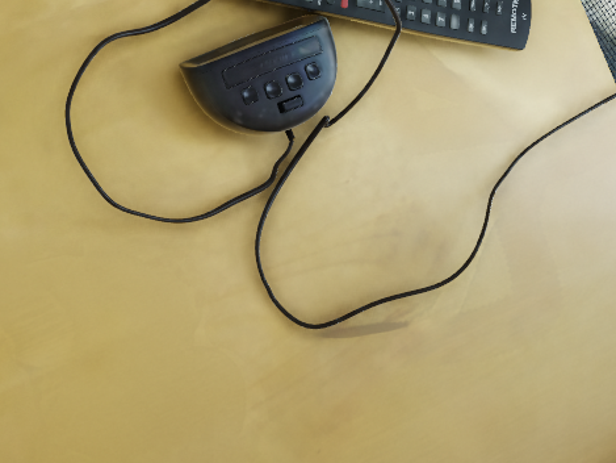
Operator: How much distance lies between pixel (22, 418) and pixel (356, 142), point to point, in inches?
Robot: 10.9
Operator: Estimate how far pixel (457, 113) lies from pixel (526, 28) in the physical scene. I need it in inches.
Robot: 3.0
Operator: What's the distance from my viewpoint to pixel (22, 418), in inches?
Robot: 29.1
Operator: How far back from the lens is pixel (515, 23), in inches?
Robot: 32.7
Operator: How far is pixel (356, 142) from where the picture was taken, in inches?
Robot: 32.2
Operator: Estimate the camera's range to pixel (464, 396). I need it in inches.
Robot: 32.7
